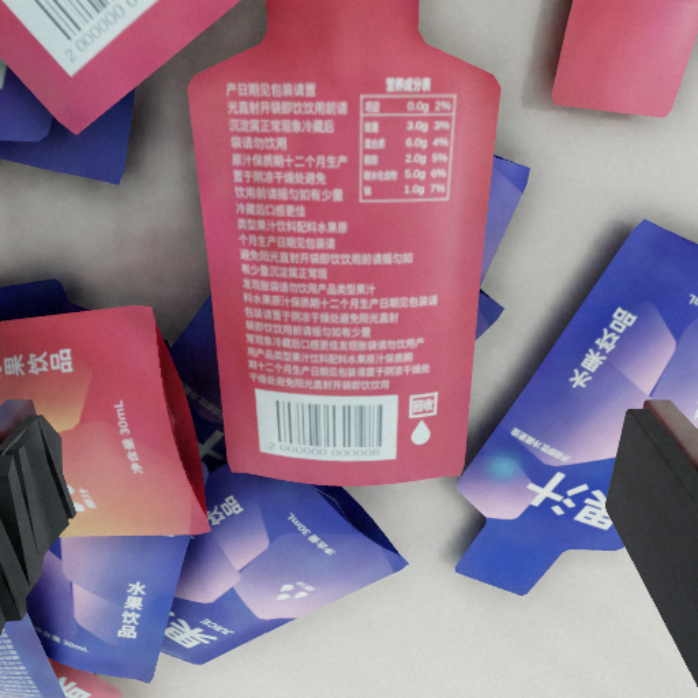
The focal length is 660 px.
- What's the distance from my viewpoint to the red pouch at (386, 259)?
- 5.9 in
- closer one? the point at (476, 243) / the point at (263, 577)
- the point at (476, 243)
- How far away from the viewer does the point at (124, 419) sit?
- 6.4 in
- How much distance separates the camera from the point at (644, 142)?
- 6.7 in
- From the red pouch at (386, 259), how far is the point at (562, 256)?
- 2.5 in
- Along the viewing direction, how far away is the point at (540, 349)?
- 7.9 in
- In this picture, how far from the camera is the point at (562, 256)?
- 7.3 in
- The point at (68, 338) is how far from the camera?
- 6.4 in
